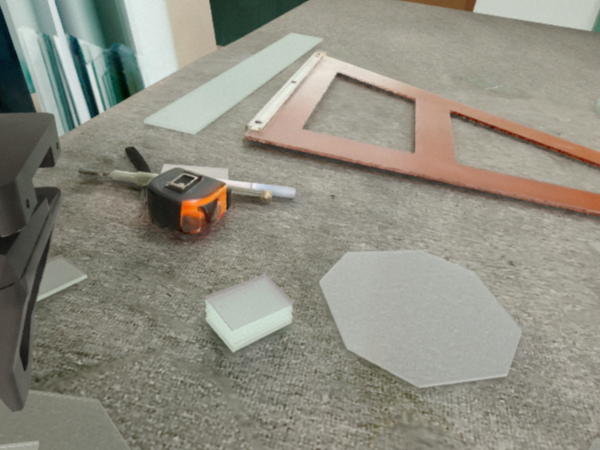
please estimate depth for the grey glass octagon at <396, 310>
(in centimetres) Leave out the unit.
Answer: 36.5
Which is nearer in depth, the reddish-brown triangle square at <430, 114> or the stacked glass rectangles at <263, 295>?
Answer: stacked glass rectangles
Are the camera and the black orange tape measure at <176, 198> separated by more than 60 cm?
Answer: No.
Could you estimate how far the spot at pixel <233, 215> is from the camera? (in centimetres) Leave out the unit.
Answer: 45.4
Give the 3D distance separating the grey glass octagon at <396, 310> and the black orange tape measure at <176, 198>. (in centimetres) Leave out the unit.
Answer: 20.3
